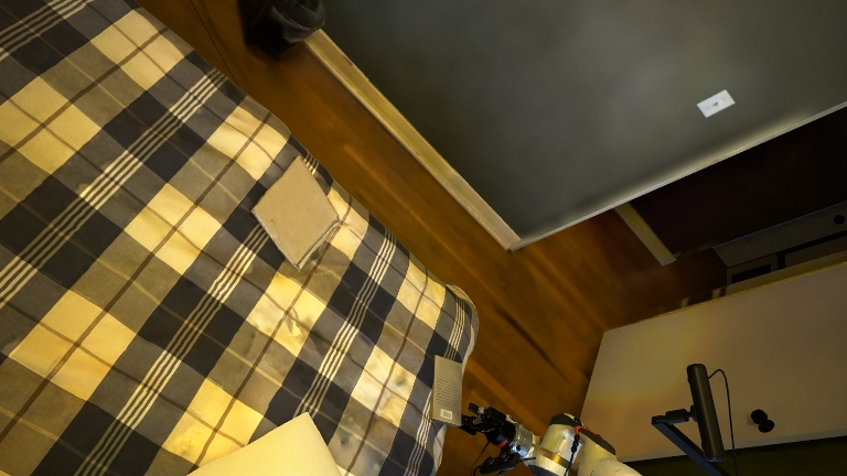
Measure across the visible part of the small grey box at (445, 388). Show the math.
Actual size ≈ 17.2 cm
Endpoints: (444, 424), (447, 359)
Size in the image = √((447 − 444)² + (424 − 359)²) = 65 px
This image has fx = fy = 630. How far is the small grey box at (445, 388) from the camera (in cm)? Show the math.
Distance from the camera = focal length × actual size / size in the image = 630 × 17.2 / 65 = 166.7 cm
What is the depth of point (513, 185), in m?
2.943
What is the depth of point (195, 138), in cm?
143.6
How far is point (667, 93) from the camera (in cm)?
239.1
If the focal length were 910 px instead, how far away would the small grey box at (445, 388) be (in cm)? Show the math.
Distance from the camera = focal length × actual size / size in the image = 910 × 17.2 / 65 = 240.8 cm
